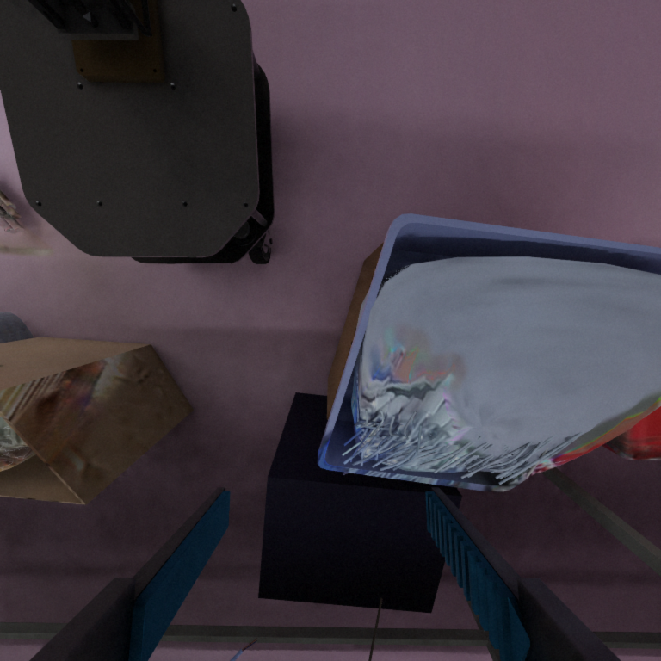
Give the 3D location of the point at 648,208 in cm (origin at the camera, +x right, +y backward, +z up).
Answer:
(126.0, -88.8, 48.3)

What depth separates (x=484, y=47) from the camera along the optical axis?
792 millimetres

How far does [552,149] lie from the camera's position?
0.85 meters

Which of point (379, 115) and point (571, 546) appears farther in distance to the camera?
point (571, 546)

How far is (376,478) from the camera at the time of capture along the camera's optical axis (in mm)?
601

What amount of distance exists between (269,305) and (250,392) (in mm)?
412

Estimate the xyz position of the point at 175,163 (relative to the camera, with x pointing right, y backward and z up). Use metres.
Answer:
(-0.346, -0.500, 0.371)

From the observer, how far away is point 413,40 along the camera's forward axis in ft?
2.58

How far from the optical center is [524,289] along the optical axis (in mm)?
415

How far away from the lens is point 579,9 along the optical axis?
2.536 feet

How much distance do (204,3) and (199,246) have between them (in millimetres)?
467

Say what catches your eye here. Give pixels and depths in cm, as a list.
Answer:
- cardboard box [81,413]: 65.5 cm

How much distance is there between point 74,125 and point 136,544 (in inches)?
70.06

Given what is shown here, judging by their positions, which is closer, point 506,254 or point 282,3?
point 506,254

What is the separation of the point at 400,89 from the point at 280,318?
958 millimetres

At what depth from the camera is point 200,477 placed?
1.11 metres

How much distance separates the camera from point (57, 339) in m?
0.96
